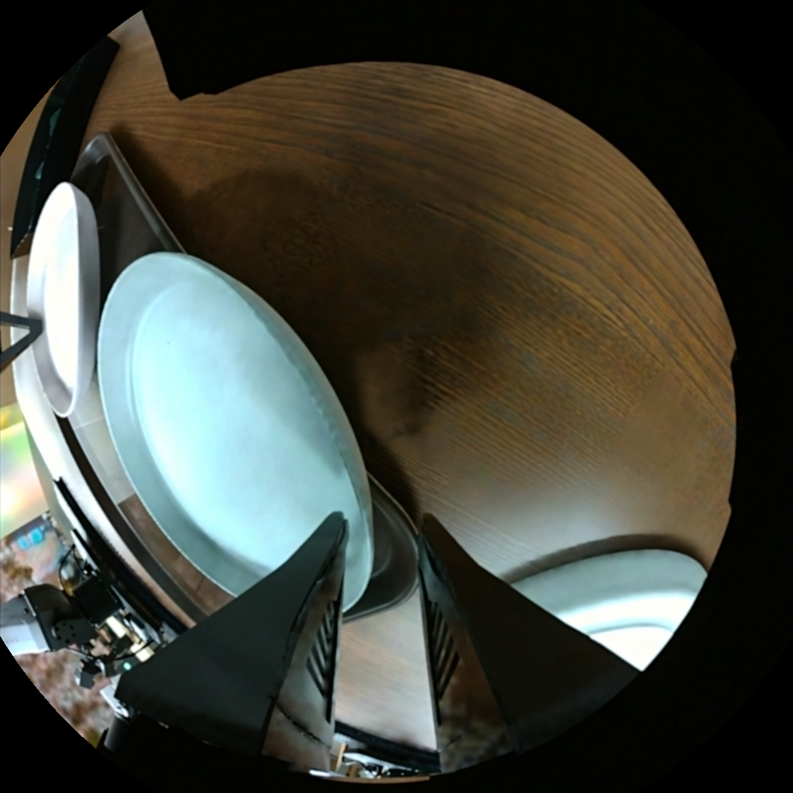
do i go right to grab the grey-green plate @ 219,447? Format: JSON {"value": false}
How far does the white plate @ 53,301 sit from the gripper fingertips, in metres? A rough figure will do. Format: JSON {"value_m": 0.34}
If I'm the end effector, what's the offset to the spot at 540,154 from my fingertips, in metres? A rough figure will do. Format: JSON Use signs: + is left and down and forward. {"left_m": -0.05, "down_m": -0.12, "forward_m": 0.03}
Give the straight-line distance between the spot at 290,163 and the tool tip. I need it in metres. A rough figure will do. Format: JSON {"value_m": 0.14}
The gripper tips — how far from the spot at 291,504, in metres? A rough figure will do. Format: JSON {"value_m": 0.05}
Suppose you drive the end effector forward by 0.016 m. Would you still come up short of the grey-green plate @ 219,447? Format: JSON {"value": true}
